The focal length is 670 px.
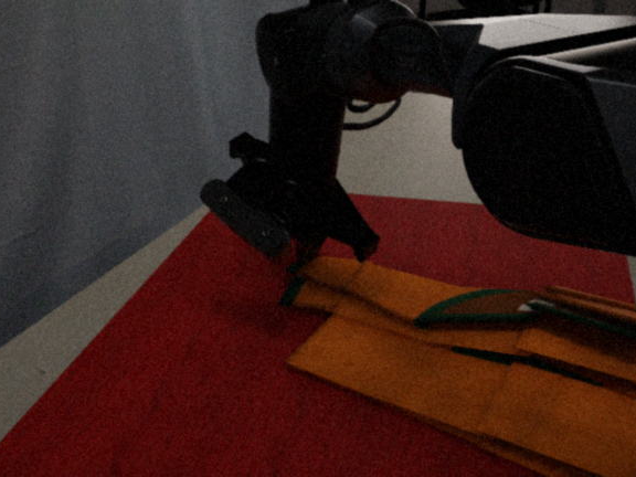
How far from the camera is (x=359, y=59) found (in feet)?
1.199

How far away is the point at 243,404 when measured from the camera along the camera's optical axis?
1.596 ft

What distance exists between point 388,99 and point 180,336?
0.930 ft

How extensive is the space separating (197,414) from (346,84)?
0.843 feet

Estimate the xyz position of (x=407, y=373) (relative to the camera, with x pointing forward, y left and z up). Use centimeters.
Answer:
(49.6, -6.6, -9.9)

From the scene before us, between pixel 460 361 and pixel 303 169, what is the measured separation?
7.34 inches

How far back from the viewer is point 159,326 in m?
0.574

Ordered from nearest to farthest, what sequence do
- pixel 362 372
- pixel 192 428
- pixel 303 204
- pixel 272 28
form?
pixel 272 28, pixel 192 428, pixel 362 372, pixel 303 204

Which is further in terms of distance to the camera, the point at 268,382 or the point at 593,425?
the point at 268,382

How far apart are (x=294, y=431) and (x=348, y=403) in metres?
0.046

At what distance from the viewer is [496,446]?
43.9cm

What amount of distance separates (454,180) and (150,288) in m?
0.529

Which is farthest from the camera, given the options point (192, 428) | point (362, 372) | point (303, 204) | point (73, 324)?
point (73, 324)

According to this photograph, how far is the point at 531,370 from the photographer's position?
48.2 centimetres

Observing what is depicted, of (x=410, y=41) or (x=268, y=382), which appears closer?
(x=410, y=41)

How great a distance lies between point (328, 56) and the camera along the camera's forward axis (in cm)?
38.1

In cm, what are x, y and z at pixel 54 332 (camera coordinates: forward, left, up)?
(70.5, 28.0, -10.0)

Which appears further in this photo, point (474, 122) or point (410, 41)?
point (410, 41)

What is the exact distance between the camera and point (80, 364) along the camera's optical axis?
532mm

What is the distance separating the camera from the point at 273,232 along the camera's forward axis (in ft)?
1.613

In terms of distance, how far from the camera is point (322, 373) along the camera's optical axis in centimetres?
50.1

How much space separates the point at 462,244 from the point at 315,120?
260 mm

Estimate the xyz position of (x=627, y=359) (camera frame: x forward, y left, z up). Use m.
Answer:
(0.466, -0.210, -0.082)
